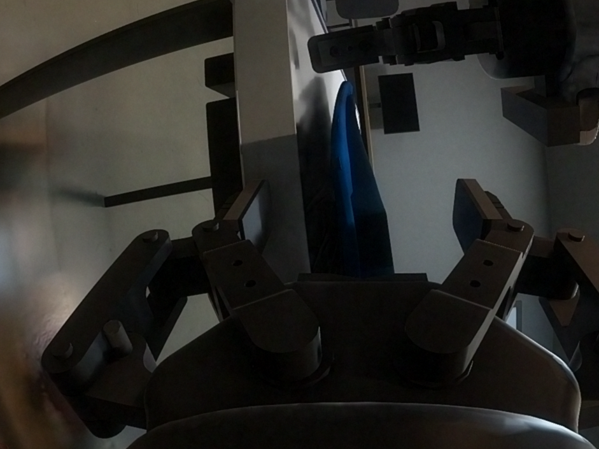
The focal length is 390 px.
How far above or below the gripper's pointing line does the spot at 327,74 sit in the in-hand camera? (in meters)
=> Up: 0.025 m.
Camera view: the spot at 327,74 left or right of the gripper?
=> Left.
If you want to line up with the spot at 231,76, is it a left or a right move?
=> Left.
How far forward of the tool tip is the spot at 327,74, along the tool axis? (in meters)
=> 0.221 m.
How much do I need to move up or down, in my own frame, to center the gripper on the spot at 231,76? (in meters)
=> Up: 0.041 m.
